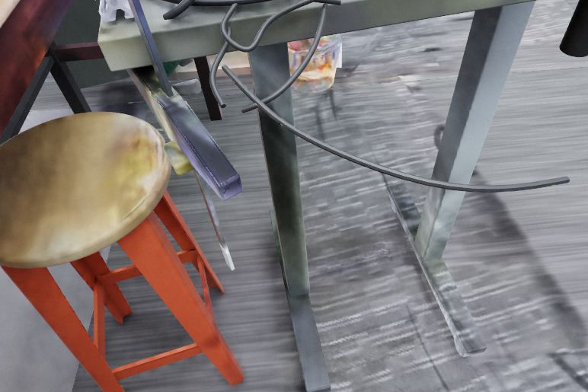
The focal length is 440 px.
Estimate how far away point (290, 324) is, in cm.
124.7
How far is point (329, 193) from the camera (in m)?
1.565
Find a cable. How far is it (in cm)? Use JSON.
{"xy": [476, 188], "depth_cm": 21.5}
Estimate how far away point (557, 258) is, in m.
1.353
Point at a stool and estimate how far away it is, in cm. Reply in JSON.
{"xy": [50, 221], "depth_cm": 63.3}
